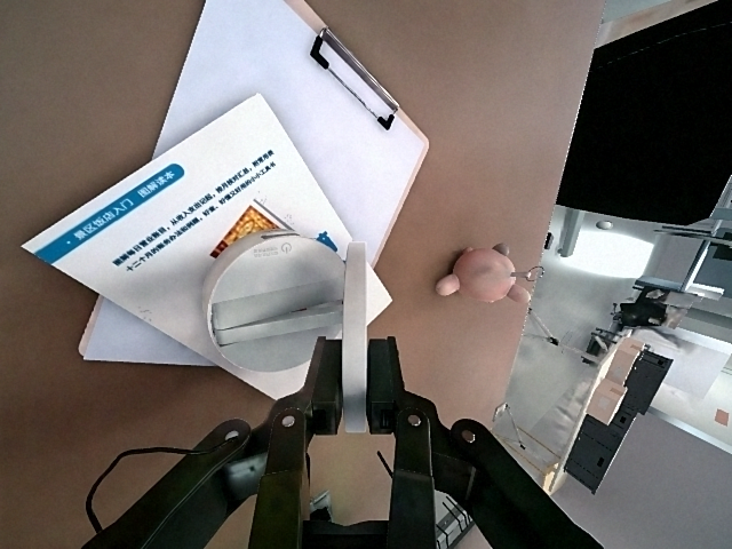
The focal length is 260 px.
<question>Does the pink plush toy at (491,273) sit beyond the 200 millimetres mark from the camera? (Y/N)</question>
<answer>Y.</answer>
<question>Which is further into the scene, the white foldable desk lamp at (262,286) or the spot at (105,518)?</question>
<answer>The spot at (105,518) is further away.</answer>
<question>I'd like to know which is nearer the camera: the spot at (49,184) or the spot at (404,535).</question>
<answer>The closer one is the spot at (404,535).</answer>
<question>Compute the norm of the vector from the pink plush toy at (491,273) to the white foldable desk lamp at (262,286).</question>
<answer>Roughly 293 millimetres.</answer>
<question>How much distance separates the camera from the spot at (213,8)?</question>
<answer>170 millimetres, roughly.</answer>
